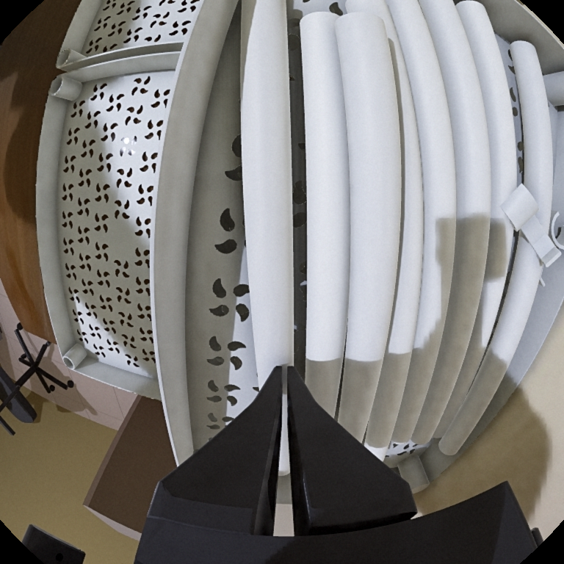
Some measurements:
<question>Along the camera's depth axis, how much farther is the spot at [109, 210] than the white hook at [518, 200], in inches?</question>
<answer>4.8 inches</answer>
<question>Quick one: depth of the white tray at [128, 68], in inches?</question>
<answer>5.3 inches</answer>
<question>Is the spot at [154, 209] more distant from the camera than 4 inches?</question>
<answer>no</answer>
